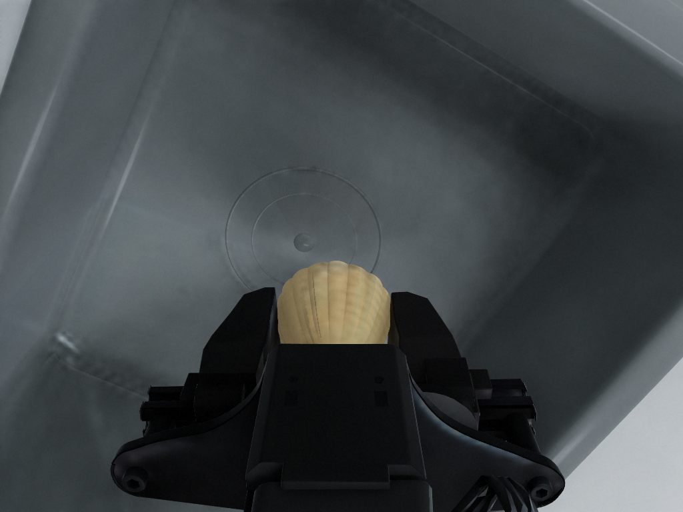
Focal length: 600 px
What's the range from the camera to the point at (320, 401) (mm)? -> about 106 mm
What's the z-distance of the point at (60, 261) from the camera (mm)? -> about 206 mm
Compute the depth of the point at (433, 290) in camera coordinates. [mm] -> about 233 mm
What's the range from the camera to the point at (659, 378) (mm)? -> about 166 mm
